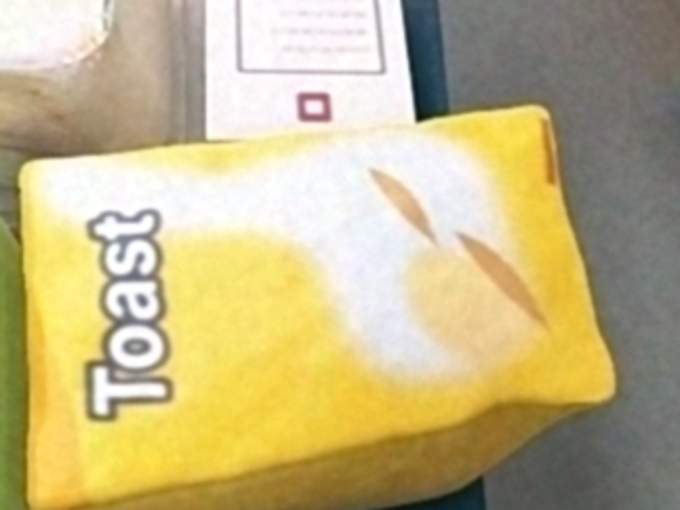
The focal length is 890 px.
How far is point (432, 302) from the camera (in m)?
0.24
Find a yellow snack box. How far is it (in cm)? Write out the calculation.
Pixel: (337, 397)
Endpoints: (27, 365), (591, 302)
Span in pixels = √((591 − 27)² + (365 − 302)²) = 568 px
Real span ≈ 14.7 cm
Distance from the camera = focal length × real span / span in pixels = 890 × 14.7 / 568 = 23.0 cm
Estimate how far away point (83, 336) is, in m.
0.23
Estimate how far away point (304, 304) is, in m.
0.23
